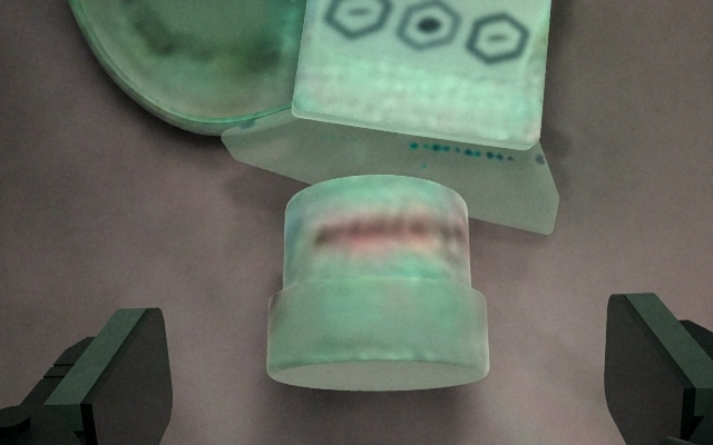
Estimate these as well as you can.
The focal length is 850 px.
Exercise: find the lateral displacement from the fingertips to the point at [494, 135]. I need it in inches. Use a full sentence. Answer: The TCP must translate sideways to align with the point at [494, 135], by 1.2 inches right.
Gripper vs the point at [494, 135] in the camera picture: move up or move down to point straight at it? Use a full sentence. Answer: In the camera picture, the jaws need to travel toward the point at [494, 135] by going up.
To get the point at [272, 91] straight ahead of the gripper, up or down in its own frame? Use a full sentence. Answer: In gripper coordinates, the vertical direction toward the point at [272, 91] is up.
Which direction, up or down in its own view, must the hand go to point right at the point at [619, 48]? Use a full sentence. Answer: To face the point at [619, 48] head-on, the arm should shift in its camera frame up.
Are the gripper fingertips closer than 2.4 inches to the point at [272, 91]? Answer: no
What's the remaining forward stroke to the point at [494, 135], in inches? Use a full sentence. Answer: The point at [494, 135] lies ahead of the gripper tips, along the gripper axis, by 3.9 inches.
